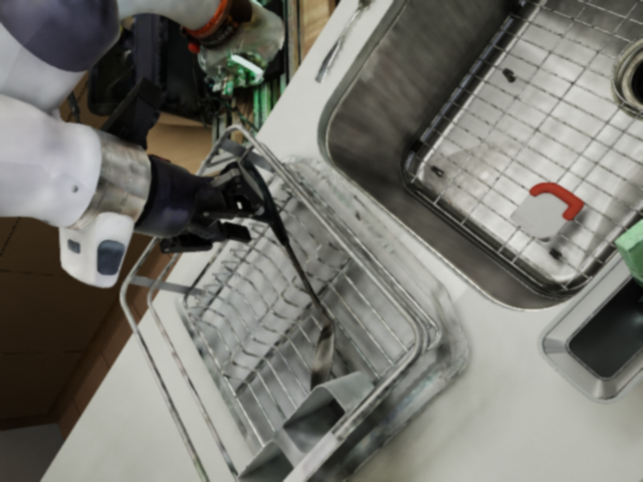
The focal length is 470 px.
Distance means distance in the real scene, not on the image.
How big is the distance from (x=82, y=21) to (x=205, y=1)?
22.44 inches

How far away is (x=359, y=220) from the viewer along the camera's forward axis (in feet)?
2.035

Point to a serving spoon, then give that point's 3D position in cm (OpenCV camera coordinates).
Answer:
[326,364], at (0.5, 14.6, 56.2)

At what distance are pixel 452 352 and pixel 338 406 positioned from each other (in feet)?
0.476

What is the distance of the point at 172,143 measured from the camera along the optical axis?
122.7cm

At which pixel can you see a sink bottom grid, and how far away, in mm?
(419, 142), 832 mm

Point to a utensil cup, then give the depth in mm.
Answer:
[289,452], 473 mm

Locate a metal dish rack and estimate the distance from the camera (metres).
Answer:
(368, 268), 0.456 metres

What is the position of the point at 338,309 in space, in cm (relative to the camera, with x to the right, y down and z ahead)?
(2.2, 9.0, 61.8)

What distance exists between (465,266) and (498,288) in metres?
0.048

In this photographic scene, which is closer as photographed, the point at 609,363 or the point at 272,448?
the point at 609,363

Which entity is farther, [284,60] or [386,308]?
[284,60]

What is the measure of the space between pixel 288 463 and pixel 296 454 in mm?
110

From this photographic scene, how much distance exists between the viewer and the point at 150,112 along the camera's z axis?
0.447 meters

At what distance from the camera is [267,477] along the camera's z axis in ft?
1.735

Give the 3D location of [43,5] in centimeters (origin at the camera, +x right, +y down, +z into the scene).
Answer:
(-18.6, -15.8, 31.8)

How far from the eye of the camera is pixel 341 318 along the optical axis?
61.3 cm

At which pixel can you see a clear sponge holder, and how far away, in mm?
(579, 345), 453 mm

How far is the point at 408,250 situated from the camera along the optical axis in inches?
22.58

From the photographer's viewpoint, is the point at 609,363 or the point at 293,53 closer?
the point at 609,363

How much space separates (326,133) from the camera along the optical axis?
0.706 meters

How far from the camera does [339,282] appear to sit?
624 mm
